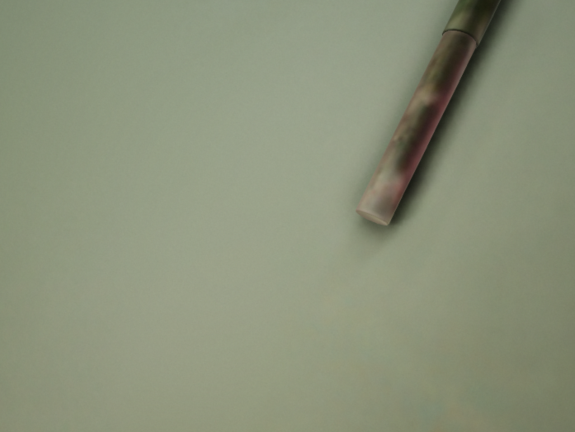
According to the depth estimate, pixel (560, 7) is 19.0 centimeters from the camera.
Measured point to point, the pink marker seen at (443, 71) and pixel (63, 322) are 16.3 centimeters apart.
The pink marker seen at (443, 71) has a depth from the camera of 18.1 centimeters.
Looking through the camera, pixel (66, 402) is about 20.4 centimeters away.
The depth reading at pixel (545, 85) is 18.6 centimeters.
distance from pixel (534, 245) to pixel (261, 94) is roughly 10.9 centimeters
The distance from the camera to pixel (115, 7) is 23.4 centimeters.
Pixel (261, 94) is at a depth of 21.0 centimeters.
